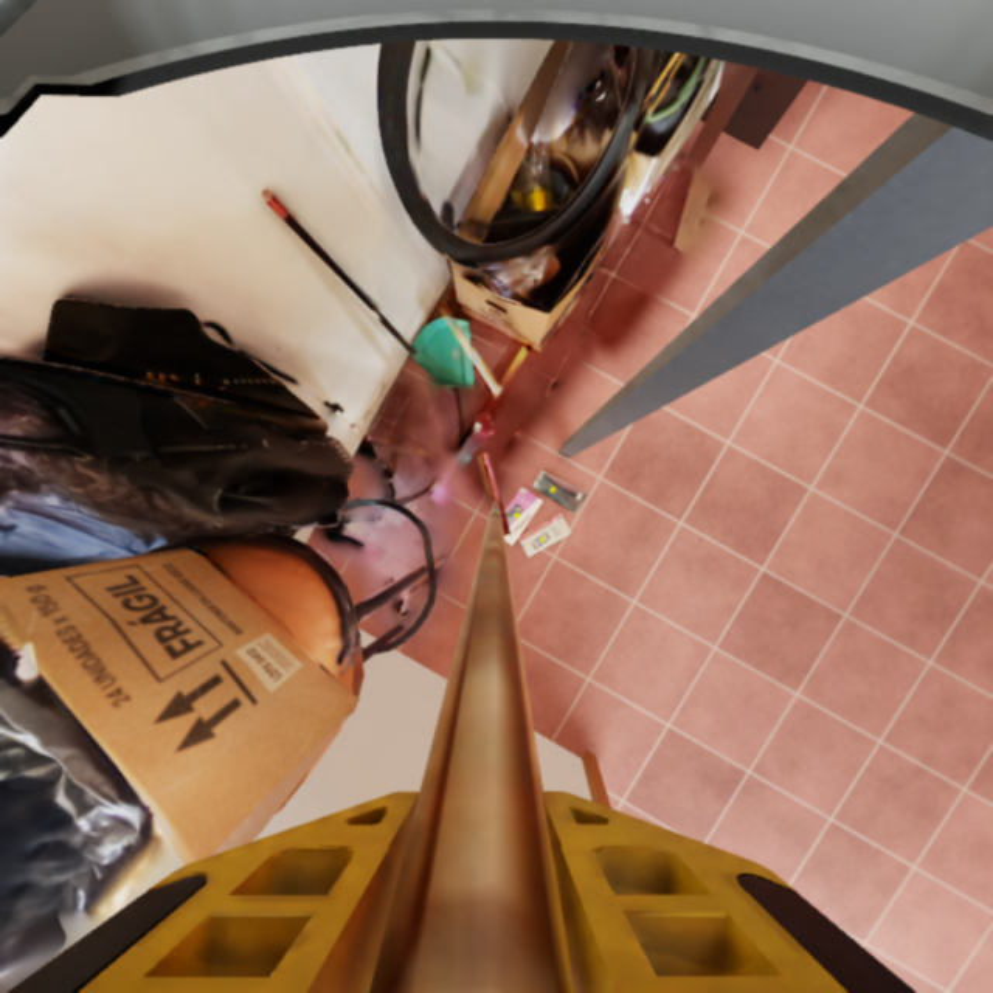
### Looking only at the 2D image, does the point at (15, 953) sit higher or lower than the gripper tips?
lower

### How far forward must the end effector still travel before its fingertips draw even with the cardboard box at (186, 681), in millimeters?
about 297 mm

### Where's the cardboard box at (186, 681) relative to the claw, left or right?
left

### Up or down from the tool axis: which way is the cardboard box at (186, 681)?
down

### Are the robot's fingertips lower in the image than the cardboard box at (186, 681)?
yes

